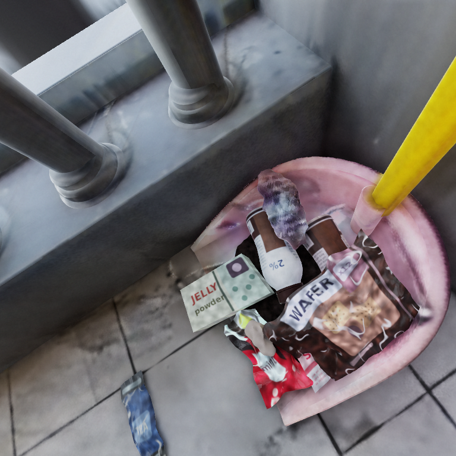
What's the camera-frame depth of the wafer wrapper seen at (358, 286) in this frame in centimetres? 23.9 cm.
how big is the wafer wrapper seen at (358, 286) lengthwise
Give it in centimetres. 14.9 cm.
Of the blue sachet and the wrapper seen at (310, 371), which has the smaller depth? The wrapper.
